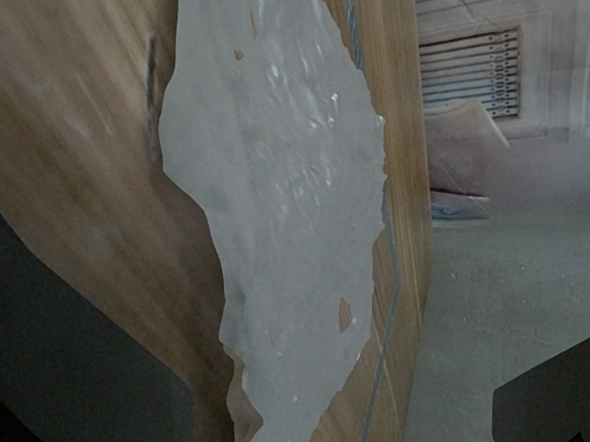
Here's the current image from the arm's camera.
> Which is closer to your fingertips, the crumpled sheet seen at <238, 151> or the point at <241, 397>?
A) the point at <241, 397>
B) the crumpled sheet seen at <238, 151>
A
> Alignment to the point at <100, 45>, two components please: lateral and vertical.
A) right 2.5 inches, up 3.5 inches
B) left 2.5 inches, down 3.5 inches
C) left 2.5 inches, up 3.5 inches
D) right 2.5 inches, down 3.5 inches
C
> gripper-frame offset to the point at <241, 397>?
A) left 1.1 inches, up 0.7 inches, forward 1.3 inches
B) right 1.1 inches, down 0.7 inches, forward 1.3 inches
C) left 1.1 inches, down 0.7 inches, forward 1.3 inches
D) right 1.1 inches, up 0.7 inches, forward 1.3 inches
C
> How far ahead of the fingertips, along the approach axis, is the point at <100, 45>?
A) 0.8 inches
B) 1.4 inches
A
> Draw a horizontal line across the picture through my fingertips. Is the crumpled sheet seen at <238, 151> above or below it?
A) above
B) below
A
